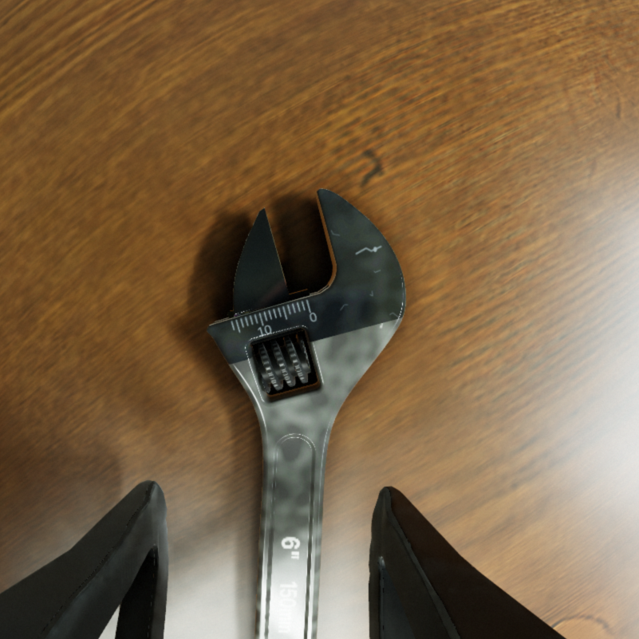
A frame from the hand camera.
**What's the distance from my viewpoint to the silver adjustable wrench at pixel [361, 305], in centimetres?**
Looks like 9.6cm.

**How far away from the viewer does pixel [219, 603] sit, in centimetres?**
I'd say 11.2cm.

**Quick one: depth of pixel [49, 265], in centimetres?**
Somewhere near 10.3cm.

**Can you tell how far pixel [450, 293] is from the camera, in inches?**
Depth: 4.3in.

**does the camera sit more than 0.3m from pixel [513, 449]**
No.

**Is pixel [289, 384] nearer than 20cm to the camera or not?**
Yes.

